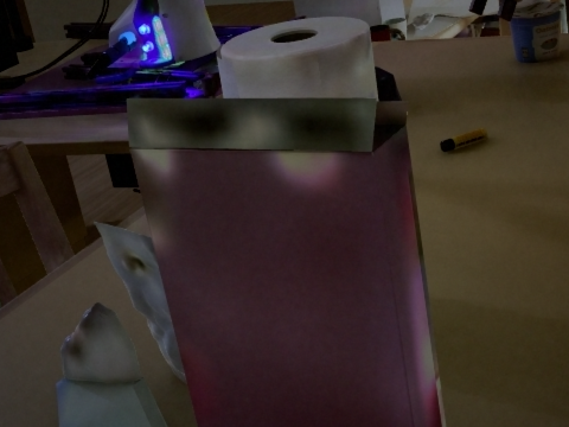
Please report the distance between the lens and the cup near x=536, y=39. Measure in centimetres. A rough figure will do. 168 centimetres
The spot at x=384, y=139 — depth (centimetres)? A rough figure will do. 63 centimetres
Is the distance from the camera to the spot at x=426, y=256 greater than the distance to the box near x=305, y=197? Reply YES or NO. YES
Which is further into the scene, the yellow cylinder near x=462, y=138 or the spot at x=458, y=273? the yellow cylinder near x=462, y=138
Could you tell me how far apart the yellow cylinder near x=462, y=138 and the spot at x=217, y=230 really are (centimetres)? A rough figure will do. 75 centimetres
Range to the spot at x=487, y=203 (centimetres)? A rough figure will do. 120 centimetres
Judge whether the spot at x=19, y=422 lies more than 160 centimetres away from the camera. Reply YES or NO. NO
